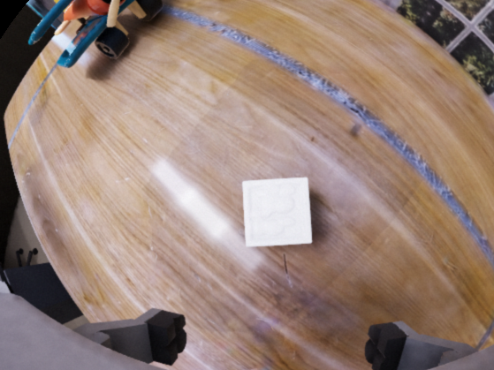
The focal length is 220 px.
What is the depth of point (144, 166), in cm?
23.8
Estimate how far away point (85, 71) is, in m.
0.25
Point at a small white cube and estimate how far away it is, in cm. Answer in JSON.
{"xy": [283, 222], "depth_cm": 17.7}
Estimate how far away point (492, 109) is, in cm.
23.8
